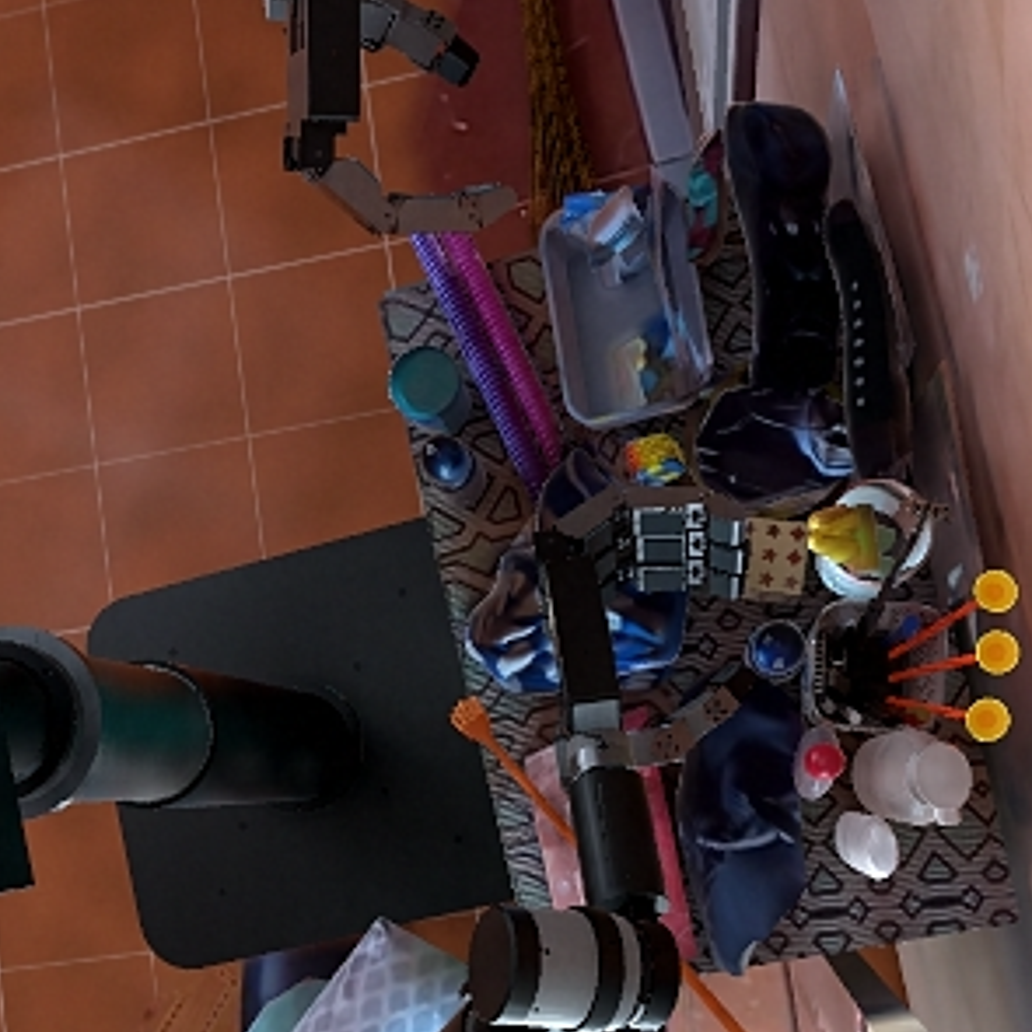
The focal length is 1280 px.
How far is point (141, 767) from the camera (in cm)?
118.9
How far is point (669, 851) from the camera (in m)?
1.005
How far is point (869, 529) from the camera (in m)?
0.873
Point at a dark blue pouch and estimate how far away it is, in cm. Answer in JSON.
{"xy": [750, 750], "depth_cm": 96.8}
